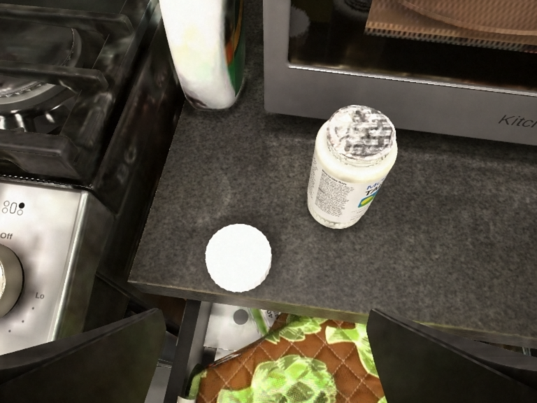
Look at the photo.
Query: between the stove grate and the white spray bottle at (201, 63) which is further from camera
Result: white spray bottle
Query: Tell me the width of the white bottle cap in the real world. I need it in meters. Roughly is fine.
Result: 0.05
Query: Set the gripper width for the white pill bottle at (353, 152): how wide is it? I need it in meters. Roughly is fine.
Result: 0.05
